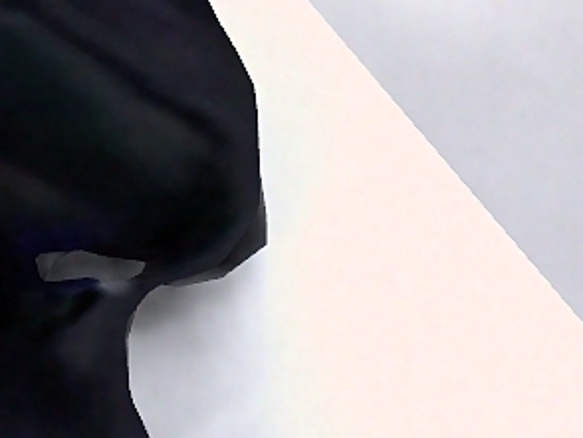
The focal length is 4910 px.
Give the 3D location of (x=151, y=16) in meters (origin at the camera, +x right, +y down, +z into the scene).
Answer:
(-0.058, -0.084, 2.032)

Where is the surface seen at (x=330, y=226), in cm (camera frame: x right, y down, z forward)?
(1.6, 0.3, 205.3)

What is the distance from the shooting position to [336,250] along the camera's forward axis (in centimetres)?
204.7

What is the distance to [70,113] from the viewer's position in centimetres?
201.0

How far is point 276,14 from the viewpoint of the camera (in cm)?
211.3

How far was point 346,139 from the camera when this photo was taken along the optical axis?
2.079 metres

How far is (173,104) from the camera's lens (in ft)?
6.614

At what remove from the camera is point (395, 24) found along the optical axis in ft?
7.506

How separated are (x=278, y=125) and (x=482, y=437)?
17.2cm

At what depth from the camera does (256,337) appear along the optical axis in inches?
79.47

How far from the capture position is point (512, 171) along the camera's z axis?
2.244m

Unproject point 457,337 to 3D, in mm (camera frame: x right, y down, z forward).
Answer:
(68, 49, 2027)

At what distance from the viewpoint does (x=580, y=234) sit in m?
2.230
